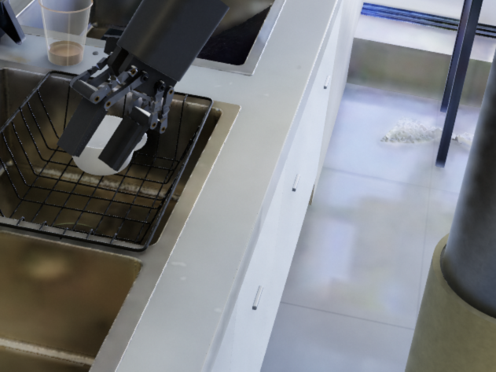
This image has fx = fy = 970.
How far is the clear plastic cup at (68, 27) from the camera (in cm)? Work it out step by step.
True span: about 6.2 cm
Opposite edges: (44, 27), (87, 27)
Span in pixels = 87 - 44 = 43 px
Distance from the camera = focal length * true span / span in pixels = 970 * 6.2 / 43 = 139.9 cm
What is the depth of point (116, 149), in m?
1.009
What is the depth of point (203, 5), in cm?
96.0
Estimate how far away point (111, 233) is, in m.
1.405
